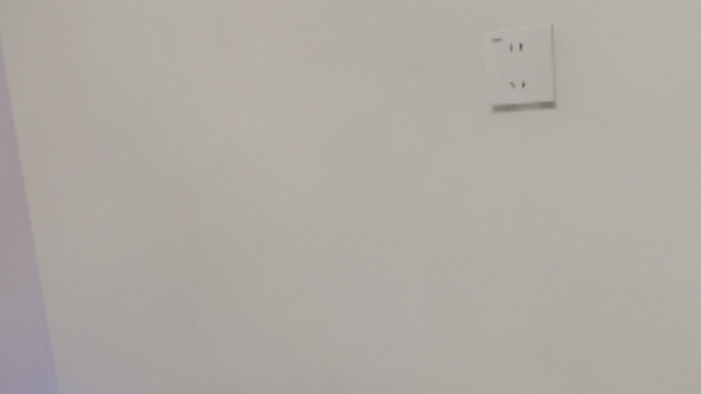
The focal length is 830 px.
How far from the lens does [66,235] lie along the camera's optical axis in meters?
1.602

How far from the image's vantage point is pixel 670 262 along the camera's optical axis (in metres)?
0.921

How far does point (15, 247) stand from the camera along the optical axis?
1640 mm

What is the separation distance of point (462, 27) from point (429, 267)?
0.312 metres

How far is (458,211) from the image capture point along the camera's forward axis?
1076 millimetres

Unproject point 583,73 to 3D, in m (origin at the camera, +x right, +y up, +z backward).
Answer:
(0.264, 0.138, -0.952)

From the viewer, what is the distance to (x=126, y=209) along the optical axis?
1.480 m

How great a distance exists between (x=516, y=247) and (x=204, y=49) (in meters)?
0.585

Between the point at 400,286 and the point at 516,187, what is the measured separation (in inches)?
9.02

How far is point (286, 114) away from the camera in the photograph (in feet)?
4.023

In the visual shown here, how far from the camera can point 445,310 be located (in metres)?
1.109

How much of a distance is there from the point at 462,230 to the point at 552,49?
0.834 feet

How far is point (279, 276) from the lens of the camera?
4.213ft

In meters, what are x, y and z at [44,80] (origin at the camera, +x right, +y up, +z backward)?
(-0.560, 0.210, -1.563)

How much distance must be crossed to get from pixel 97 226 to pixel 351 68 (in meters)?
0.650

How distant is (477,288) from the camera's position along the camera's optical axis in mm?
1075

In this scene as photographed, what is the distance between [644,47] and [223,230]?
71.1 centimetres

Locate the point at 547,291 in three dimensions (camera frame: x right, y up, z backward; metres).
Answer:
(0.243, -0.117, -1.016)
